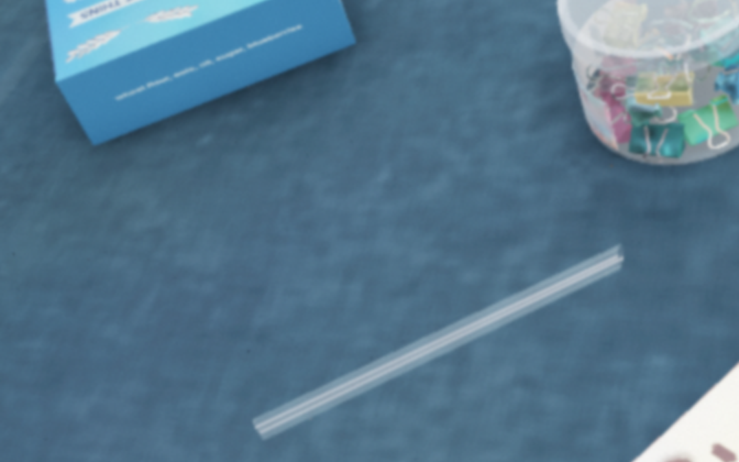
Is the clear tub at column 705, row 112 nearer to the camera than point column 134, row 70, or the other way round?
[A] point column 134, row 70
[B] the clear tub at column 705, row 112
[B]
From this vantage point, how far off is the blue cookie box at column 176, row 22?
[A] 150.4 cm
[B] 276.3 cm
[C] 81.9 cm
[C]
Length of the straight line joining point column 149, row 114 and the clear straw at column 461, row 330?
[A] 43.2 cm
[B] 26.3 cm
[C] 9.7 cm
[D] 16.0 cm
[B]
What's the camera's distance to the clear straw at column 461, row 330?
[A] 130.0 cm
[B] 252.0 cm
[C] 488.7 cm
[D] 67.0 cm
[D]
